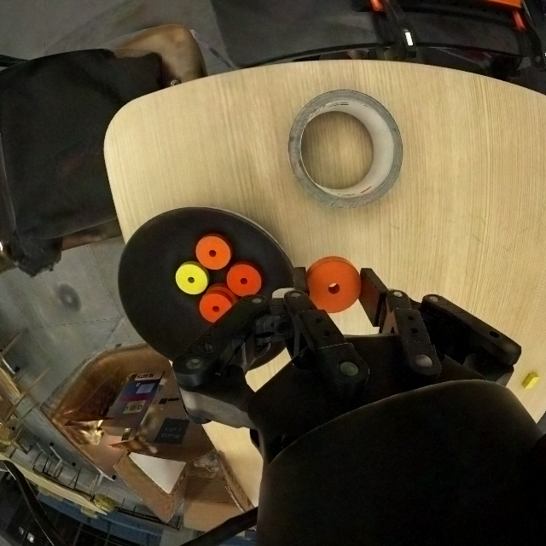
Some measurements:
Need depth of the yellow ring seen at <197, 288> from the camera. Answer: Approximately 28.4 cm.
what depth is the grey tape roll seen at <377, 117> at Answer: Approximately 18.0 cm.
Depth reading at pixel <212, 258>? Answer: Approximately 26.9 cm.
